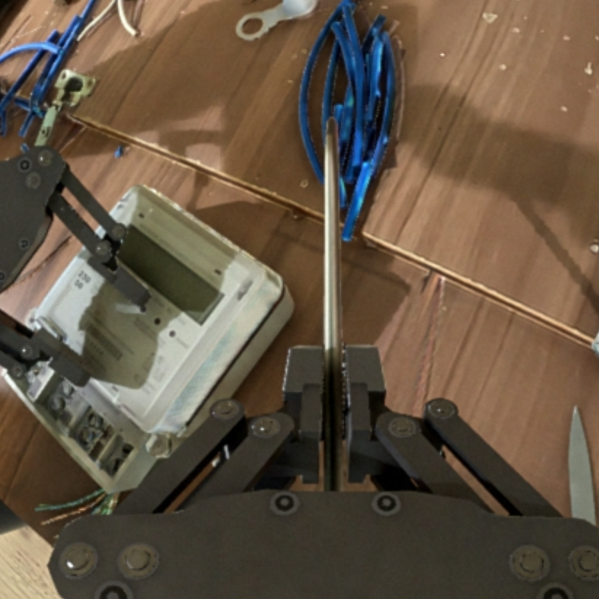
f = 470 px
Query: Give the straight-line distance between the white nozzle at pixel (305, 3) and the tool tip. Roughly is fine. Answer in a sentence.
Result: The gap is 24 centimeters.
